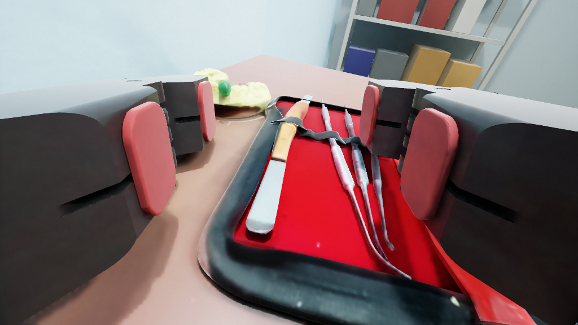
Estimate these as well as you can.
With the wax knife at (268, 187) as zero, what's the depth of the metal probe at (356, 154)?
1.5 inches

What is the true 3D distance from the spot at (162, 225) to the metal probe at (356, 154)?
4.7 inches

What distance is the spot at (85, 218) from the camera at?
2.2 inches

